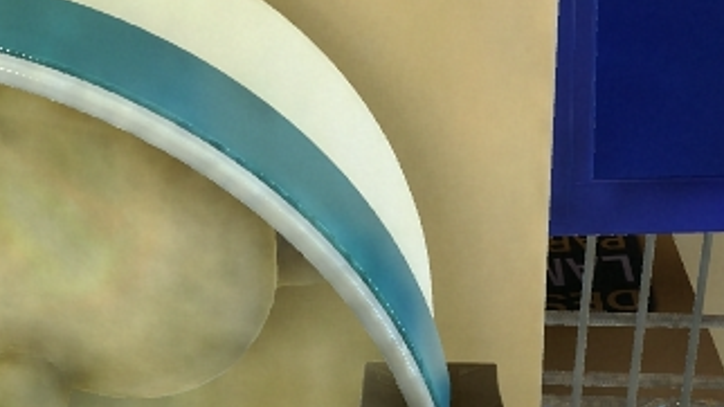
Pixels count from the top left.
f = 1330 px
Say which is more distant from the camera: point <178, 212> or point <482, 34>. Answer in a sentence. For point <178, 212> versus point <482, 34>, the deeper object is point <482, 34>.
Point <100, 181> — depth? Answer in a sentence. Measured from the camera, point <100, 181> is 16.2 centimeters away.
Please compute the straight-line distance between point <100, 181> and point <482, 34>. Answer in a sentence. The 3D distance between point <100, 181> and point <482, 34> comes to 5.8 centimeters.
